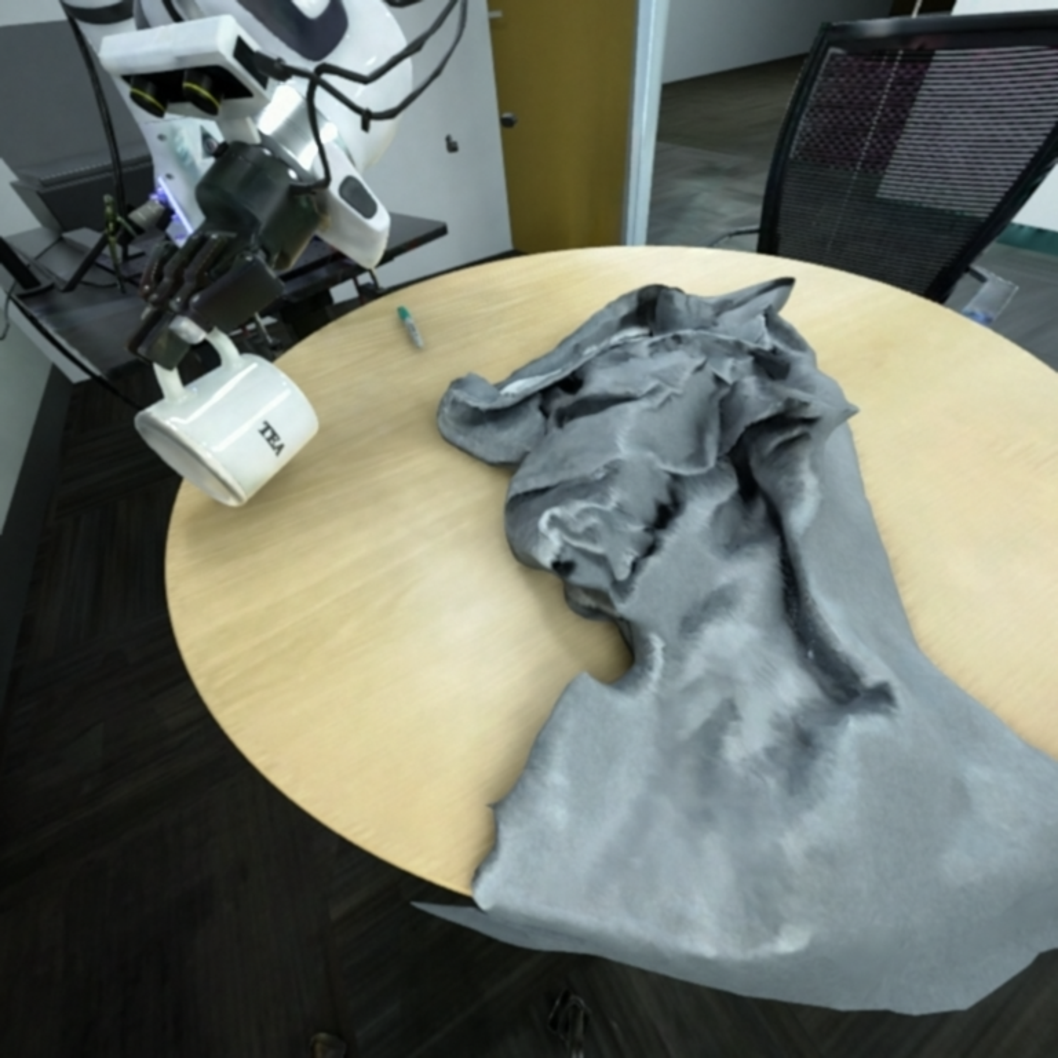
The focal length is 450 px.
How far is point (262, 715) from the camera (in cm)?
29.8
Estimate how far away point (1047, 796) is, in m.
0.223
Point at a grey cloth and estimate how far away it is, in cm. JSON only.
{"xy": [685, 504], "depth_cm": 31.8}
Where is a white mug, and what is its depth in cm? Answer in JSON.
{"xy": [254, 420], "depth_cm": 37.6}
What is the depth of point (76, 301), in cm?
73.6
